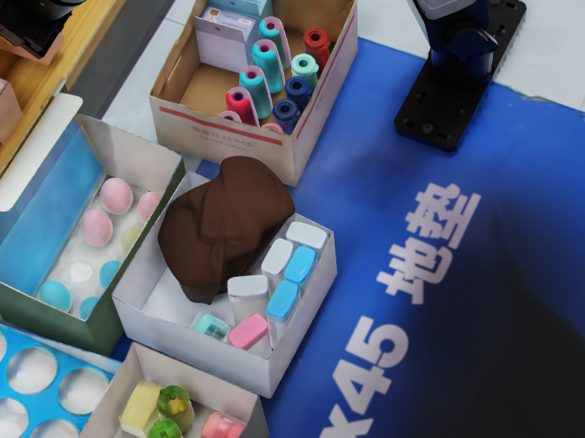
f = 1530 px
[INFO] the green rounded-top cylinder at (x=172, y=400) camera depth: 1.3 metres
